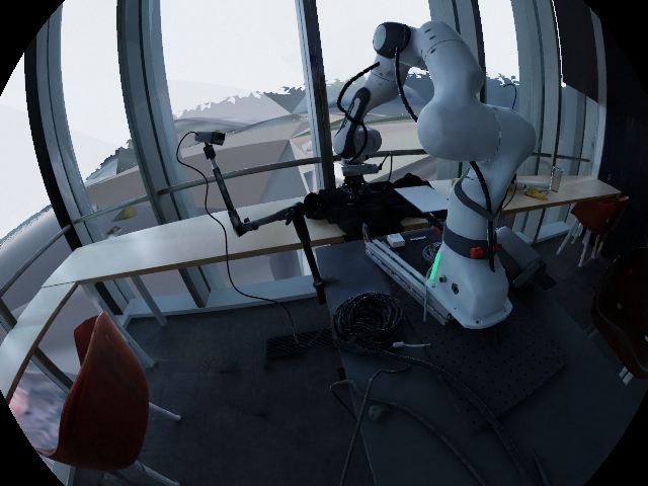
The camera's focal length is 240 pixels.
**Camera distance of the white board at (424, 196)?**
41.1 in

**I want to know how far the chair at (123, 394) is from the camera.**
18.4 in

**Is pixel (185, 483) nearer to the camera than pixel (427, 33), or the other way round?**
pixel (427, 33)

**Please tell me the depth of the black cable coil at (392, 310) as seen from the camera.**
20.3 in

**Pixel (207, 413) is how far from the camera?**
37.1 in

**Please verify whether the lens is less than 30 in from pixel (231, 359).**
no

